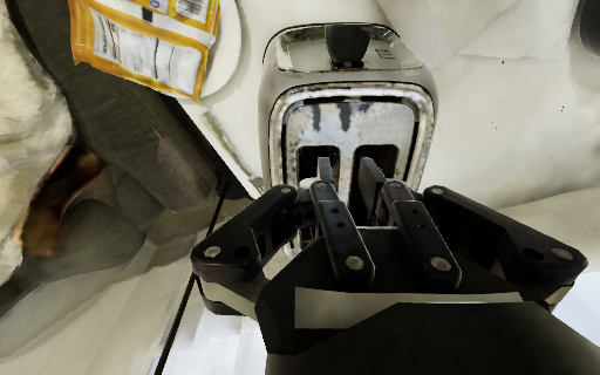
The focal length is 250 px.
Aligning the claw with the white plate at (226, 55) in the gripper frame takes twelve centimetres to the left and seven centimetres up.
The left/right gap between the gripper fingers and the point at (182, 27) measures seventeen centimetres to the left.
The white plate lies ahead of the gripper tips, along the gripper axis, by twenty-one centimetres.
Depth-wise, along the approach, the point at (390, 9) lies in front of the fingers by eighteen centimetres.
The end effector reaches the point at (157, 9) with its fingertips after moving nineteen centimetres to the left, eleven centimetres up and eighteen centimetres forward.
